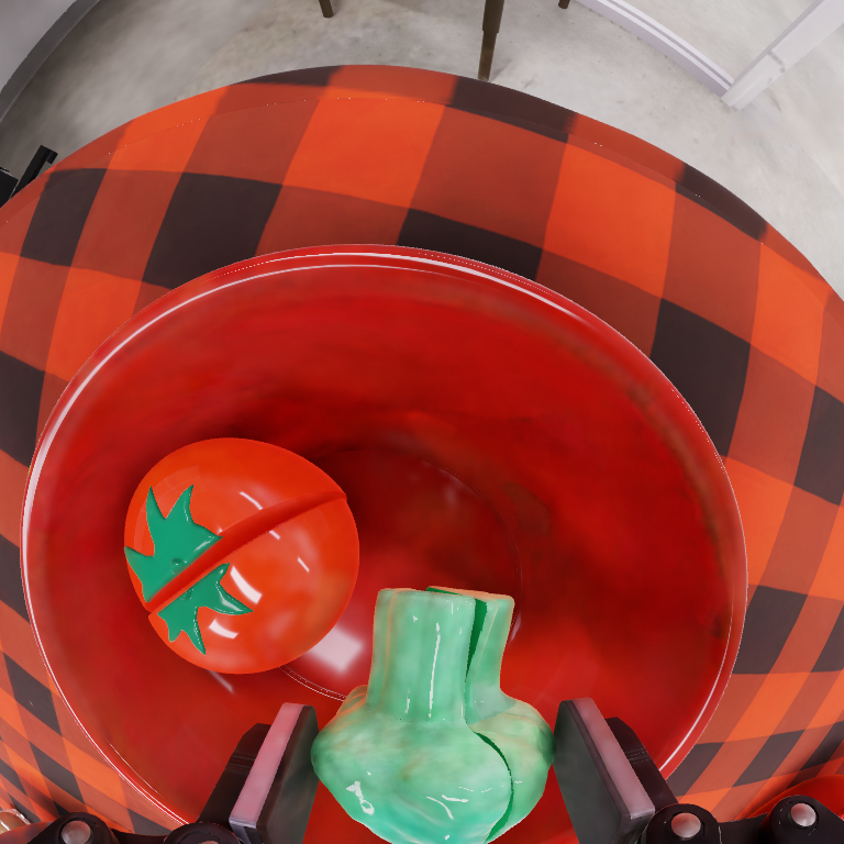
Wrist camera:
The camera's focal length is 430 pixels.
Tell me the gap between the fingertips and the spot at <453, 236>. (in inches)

Roughly 4.9 inches.

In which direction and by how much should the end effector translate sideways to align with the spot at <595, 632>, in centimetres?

4.4 centimetres right or so.

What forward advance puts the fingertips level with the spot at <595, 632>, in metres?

Still 0.020 metres.

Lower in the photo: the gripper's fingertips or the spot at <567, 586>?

In the photo, the gripper's fingertips appear lower than the spot at <567, 586>.

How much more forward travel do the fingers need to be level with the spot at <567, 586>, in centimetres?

Approx. 2.8 centimetres.

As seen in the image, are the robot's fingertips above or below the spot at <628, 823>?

In the image, the robot's fingertips are above the spot at <628, 823>.

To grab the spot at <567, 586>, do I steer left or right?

Right for the spot at <567, 586>.

